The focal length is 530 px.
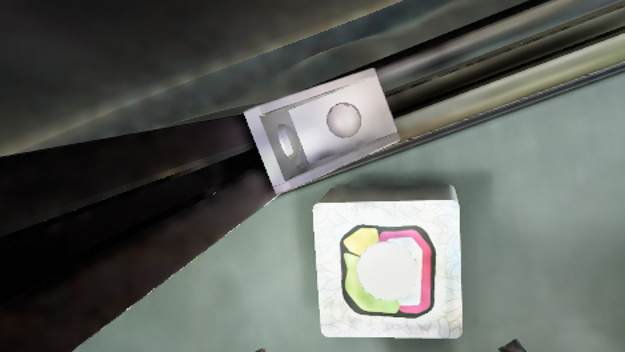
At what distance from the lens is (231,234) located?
0.167 m

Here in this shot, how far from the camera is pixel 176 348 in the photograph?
178mm

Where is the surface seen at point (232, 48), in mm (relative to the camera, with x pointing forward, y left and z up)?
(105, 16, 25)

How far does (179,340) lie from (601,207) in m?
0.136

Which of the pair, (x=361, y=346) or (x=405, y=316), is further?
(x=361, y=346)

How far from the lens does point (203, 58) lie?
0.106 metres

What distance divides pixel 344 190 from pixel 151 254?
3.47 inches

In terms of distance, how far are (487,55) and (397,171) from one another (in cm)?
4.3

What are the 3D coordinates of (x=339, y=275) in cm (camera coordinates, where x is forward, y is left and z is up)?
(13.8, -0.7, -2.6)

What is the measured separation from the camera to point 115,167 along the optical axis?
0.068 metres

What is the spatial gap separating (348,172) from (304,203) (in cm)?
1.6

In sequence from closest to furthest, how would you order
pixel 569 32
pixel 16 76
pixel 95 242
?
pixel 95 242 < pixel 16 76 < pixel 569 32

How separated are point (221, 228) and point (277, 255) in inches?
3.07

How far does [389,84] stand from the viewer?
0.130m

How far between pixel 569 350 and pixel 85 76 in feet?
0.474

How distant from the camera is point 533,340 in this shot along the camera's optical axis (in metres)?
0.152

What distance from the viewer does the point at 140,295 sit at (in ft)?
0.211

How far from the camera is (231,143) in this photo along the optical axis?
104 millimetres

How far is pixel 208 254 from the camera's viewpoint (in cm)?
17.0

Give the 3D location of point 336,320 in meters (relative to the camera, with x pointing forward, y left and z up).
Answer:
(0.141, -0.006, -0.038)

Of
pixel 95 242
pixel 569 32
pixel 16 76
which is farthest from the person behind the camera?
pixel 569 32

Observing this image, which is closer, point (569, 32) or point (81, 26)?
point (81, 26)

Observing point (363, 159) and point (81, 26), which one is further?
point (363, 159)
